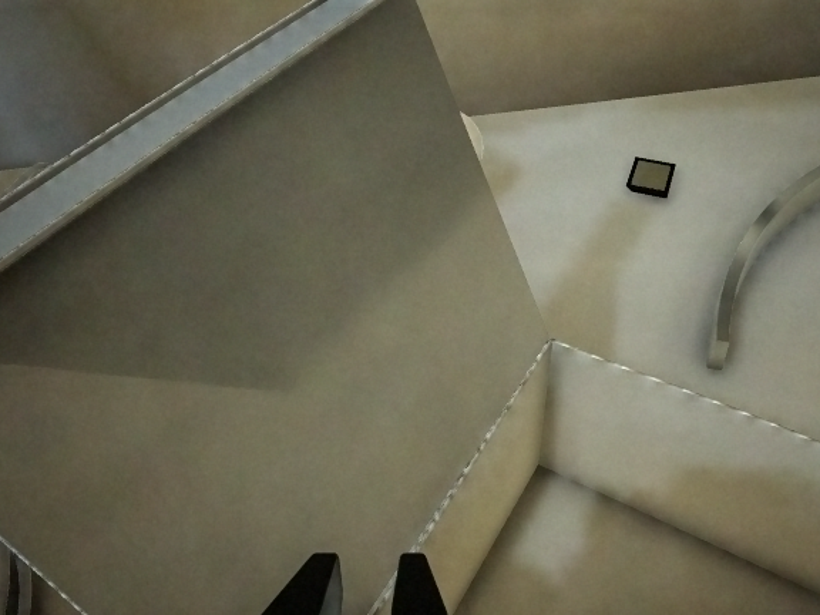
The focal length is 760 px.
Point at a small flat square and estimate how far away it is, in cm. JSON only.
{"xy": [652, 170], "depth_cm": 44.5}
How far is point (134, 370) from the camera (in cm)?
14.1
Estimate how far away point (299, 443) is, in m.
0.174
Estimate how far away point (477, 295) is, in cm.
22.4
